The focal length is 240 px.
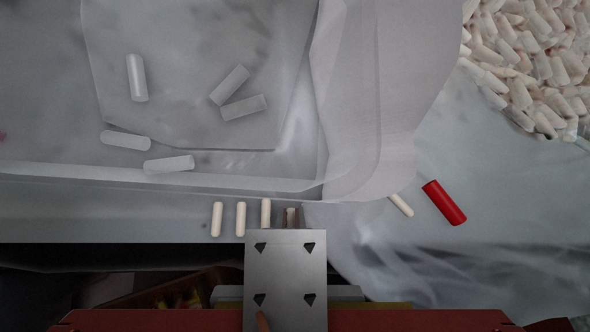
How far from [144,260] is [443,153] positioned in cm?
37.3

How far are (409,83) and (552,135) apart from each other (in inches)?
9.35

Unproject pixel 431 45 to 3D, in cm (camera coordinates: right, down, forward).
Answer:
(6.6, -5.9, 11.5)

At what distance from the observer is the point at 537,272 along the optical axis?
8.44 inches

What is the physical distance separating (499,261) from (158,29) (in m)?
0.409

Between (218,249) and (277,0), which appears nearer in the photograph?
(277,0)

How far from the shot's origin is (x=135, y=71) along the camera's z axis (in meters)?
0.231

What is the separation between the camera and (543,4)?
26.8 centimetres

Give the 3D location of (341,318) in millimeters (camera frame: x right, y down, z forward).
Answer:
(17, 54, 85)

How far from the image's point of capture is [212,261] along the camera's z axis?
0.310 metres

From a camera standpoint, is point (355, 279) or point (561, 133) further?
point (561, 133)

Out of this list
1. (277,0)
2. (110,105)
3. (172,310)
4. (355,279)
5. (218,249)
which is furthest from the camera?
(218,249)

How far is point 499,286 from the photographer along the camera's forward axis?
207mm

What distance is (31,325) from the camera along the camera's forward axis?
0.414m

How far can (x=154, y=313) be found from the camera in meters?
0.087

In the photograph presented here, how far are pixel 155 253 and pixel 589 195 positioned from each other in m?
0.482

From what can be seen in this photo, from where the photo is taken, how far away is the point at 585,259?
0.725 feet
